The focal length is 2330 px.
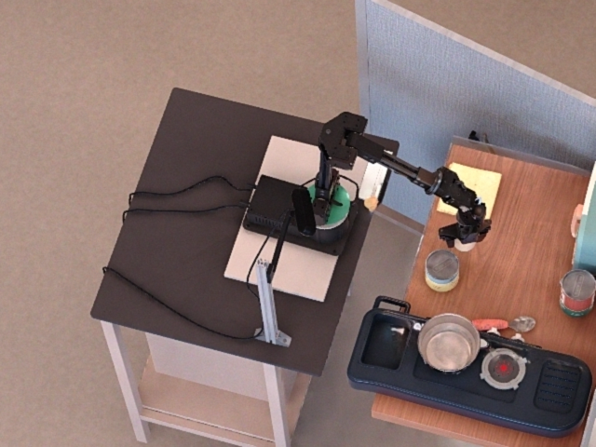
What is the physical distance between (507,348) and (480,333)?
6.0 centimetres

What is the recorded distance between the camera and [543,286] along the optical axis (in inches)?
177.87

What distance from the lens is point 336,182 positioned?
4498 millimetres

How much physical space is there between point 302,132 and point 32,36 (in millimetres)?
1191

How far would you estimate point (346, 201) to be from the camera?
4519 millimetres

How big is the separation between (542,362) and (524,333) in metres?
0.10

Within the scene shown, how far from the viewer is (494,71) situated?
4.56m

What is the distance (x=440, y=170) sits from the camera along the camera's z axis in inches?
169.73

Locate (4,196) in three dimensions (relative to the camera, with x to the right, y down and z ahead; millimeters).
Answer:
(-689, -64, 5469)

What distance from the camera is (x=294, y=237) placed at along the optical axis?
15.011ft

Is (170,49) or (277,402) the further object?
(170,49)

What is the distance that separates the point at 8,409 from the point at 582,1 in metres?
1.69

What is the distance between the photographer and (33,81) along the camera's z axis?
5.60 metres

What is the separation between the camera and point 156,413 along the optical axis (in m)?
5.03

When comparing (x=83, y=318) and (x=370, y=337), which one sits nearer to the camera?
(x=370, y=337)

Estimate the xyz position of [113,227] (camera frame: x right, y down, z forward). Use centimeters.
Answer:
(-43.0, 1.0, 541.9)

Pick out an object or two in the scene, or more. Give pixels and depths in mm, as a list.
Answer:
- spoon (529, 321): 4480 mm
- silver metal bowl (449, 336): 4427 mm
- red tomato sauce can (569, 308): 4459 mm
- toy stove (510, 378): 4388 mm

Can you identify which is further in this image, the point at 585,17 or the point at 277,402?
the point at 585,17
